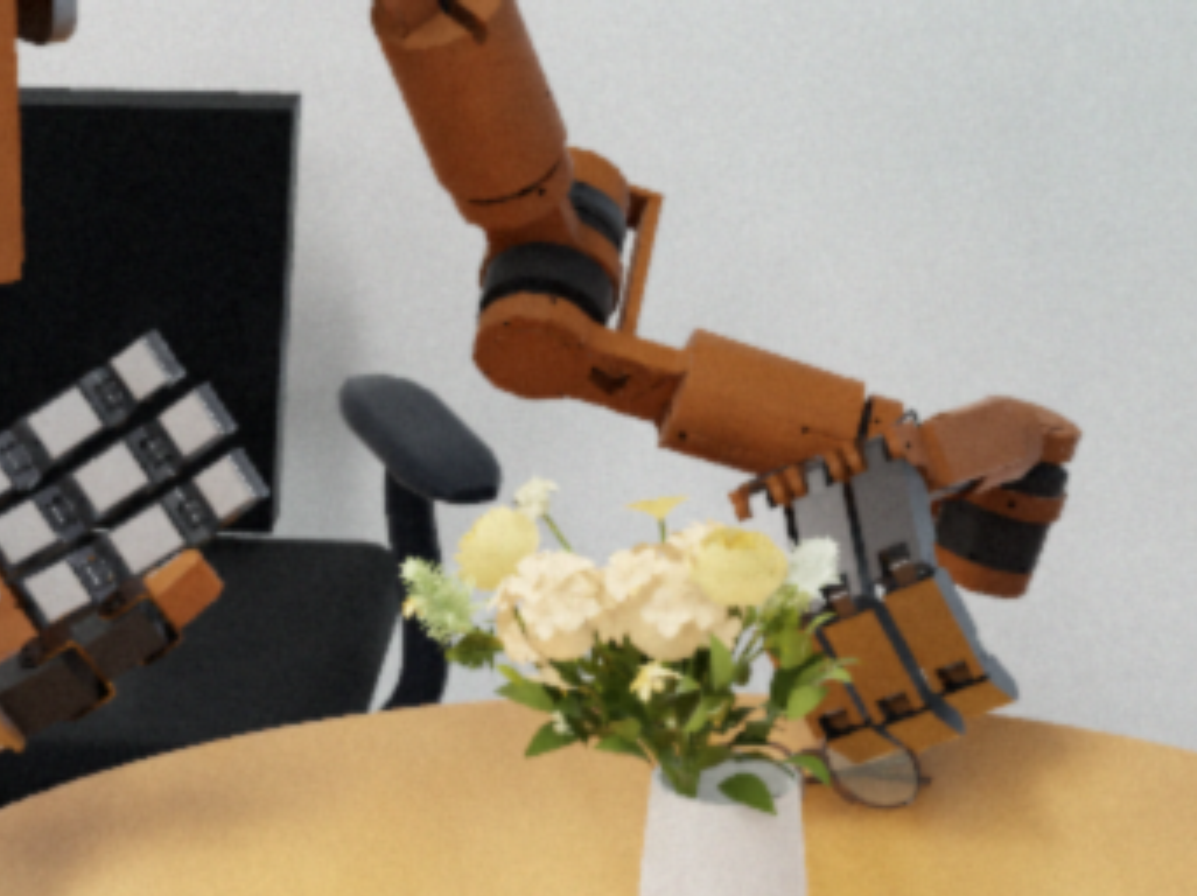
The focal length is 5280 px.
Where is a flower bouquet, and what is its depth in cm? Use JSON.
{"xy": [705, 575], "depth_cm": 239.2}
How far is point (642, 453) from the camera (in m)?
4.27
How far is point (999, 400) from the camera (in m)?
2.96
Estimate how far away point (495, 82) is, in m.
3.02
